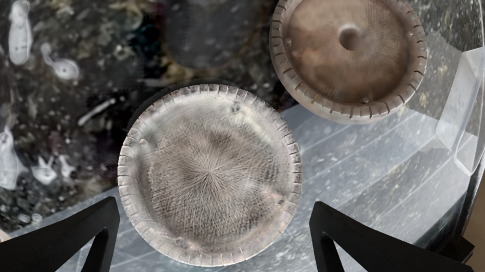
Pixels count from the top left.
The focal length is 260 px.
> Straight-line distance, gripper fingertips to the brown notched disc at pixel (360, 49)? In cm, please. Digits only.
10.2
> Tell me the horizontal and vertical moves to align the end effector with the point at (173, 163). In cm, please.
1.8 to the left, 1.9 up
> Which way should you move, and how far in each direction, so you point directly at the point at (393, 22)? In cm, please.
9.1 to the right, 8.6 up
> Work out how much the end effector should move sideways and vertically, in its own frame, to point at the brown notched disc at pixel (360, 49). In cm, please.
6.9 to the right, 6.9 up
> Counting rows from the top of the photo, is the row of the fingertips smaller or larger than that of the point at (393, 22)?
larger
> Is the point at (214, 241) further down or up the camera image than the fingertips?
down
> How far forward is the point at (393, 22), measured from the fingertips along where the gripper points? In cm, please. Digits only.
3.1
